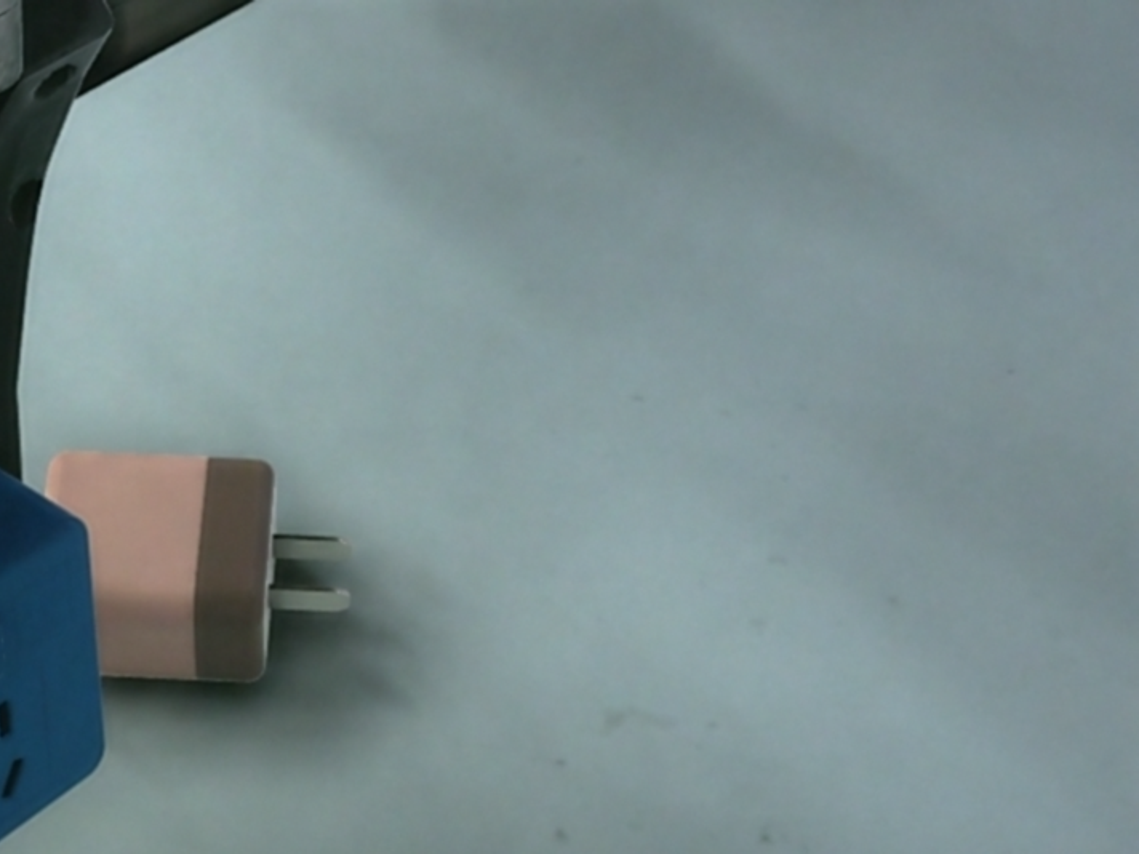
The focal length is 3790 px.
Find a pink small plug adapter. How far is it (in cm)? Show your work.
Location: (162, 578)
Edge pixels: (191, 679), (202, 456)
Size in pixels = √((202 - 191)² + (679 - 456)²) = 223 px
Physical size ≈ 4.5 cm
Distance = focal length · physical size / size in pixels = 3790 · 4.5 / 223 = 76.5 cm
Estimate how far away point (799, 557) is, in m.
0.770
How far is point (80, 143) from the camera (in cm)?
84.1
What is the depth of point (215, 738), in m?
0.743
